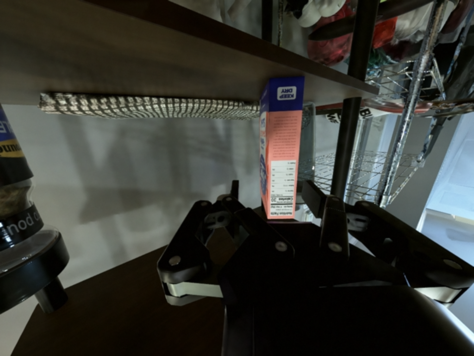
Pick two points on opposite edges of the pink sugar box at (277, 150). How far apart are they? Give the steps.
Actual span ≈ 16.4 cm
Opposite edges: (272, 218), (283, 77)
Span in pixels = √((283 - 272)² + (218 - 77)²) = 141 px
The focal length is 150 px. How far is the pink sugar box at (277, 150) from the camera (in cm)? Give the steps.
Depth = focal length · actual span / span in pixels = 150 · 16.4 / 141 = 17.4 cm
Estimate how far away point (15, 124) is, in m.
0.29
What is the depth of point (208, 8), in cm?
24.3
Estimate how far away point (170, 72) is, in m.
0.13
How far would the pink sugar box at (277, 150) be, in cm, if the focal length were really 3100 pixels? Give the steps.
Depth = focal length · actual span / span in pixels = 3100 · 16.4 / 141 = 360.6 cm
